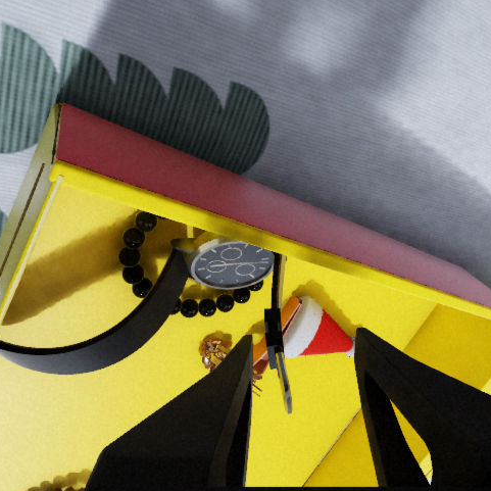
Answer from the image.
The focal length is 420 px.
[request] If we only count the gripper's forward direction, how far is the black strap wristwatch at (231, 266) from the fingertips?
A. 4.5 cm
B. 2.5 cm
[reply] A
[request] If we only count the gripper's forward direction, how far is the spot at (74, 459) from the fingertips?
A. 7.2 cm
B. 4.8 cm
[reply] B
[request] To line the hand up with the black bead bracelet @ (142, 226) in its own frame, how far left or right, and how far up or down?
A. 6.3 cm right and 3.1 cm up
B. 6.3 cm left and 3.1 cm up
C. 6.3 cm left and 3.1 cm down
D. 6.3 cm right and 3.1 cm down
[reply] B
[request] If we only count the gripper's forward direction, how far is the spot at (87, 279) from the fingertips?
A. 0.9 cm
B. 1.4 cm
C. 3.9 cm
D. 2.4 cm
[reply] C
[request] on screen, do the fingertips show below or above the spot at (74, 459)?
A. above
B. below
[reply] A
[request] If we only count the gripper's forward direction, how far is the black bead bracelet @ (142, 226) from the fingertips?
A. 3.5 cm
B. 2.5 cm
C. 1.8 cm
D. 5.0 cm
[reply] A
